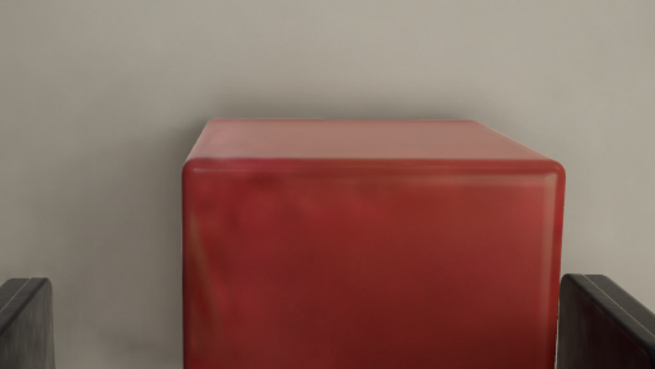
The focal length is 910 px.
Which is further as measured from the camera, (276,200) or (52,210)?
(52,210)

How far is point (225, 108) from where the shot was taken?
0.534 feet

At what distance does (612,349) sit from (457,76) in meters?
0.063

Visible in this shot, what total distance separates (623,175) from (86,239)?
3.93 inches

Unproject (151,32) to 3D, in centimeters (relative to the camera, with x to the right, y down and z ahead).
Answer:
(-3.1, -2.7, 16.0)

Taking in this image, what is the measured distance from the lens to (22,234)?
0.165 metres

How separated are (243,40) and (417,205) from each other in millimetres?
59

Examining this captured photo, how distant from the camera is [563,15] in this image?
16.4 cm

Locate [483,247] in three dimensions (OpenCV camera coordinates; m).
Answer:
(0.020, 0.008, 0.117)

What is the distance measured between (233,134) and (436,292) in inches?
1.60

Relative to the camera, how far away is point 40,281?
131 mm

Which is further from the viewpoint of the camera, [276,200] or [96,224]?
[96,224]

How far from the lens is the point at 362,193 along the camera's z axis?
0.115 m

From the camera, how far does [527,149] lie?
0.415 ft

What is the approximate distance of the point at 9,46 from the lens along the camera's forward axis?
6.23 inches

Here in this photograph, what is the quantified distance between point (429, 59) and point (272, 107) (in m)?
0.030

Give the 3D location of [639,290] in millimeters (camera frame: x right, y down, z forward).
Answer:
(59, 20, 174)

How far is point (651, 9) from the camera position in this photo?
165 millimetres

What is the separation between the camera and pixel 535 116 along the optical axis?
0.547 ft
